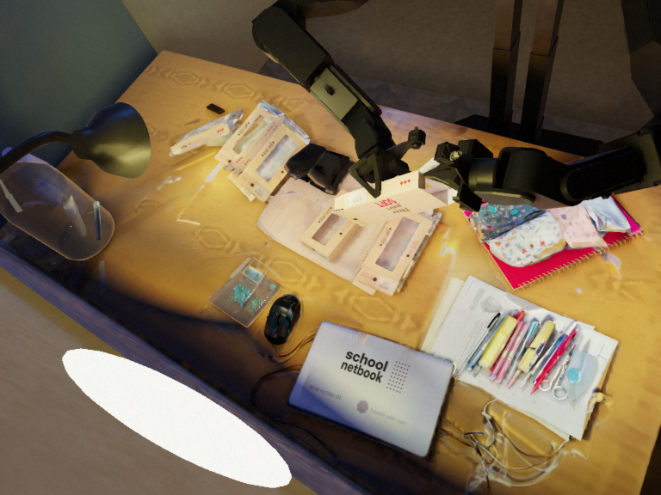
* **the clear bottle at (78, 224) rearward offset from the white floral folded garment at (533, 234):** 0.30 meters
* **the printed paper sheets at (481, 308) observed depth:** 1.03 meters
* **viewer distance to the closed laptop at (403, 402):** 0.95 meters
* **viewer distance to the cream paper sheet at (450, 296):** 1.06 meters
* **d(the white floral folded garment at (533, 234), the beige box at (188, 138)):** 1.00 meters
